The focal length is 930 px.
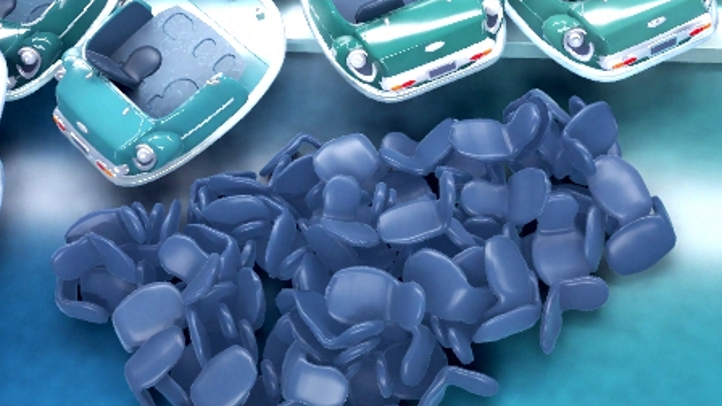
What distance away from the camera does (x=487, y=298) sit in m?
0.598

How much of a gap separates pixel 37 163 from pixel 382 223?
32.5 cm

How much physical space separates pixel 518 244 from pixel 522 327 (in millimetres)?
61

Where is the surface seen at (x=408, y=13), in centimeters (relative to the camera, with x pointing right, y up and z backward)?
(3.5, 14.0, -68.3)

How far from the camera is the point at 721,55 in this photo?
2.322ft

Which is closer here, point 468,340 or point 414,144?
point 468,340

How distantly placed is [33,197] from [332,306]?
310mm

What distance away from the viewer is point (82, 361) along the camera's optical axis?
2.191 feet

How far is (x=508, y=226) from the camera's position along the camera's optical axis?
62.7 centimetres

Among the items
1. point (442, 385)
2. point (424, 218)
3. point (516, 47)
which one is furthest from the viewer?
point (516, 47)

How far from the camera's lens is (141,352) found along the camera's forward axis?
623 millimetres

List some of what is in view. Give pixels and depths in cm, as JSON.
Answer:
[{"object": "blue seat", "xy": [616, 192], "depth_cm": 61.8}, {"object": "green shell", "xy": [173, 74], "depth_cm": 74.2}]

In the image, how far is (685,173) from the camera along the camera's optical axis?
667 millimetres

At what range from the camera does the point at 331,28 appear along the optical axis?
0.706m

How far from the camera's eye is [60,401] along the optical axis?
2.145 ft

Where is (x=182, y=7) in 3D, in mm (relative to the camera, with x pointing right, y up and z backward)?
(-147, 162, -768)

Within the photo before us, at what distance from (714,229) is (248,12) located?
1.305 ft

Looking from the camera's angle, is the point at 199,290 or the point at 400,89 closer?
the point at 199,290
